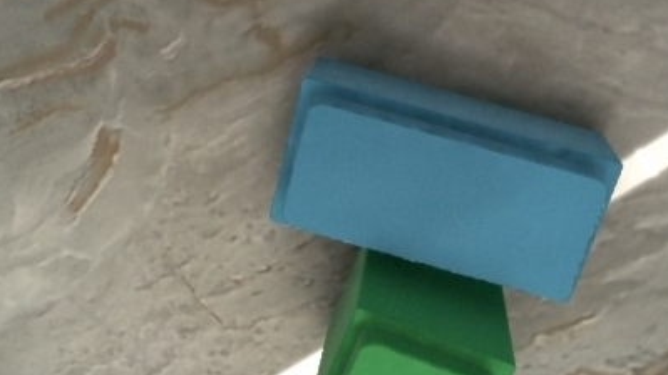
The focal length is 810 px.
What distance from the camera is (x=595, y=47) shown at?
0.165 metres

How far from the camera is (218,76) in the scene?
6.94 inches

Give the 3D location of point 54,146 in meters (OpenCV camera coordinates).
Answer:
(-0.065, -0.010, 0.187)

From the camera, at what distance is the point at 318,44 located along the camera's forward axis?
0.171 metres

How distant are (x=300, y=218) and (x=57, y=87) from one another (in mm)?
67

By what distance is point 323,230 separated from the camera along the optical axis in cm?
15.9

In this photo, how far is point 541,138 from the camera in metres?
0.155

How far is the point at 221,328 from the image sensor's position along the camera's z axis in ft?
0.654

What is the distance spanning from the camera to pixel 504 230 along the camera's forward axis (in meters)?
0.155

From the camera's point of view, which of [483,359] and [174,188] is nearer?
[483,359]

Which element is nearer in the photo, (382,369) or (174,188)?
(382,369)

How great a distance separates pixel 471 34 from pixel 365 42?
0.022 metres

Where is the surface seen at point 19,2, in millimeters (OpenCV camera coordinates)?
(-69, -40, 175)

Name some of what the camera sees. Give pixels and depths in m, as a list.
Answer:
- green toy brick [442,333]: 0.150 m
- blue toy brick [344,131]: 0.151 m

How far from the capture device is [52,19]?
0.577ft

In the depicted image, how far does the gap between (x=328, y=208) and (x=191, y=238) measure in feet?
0.157

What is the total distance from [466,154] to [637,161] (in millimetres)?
46
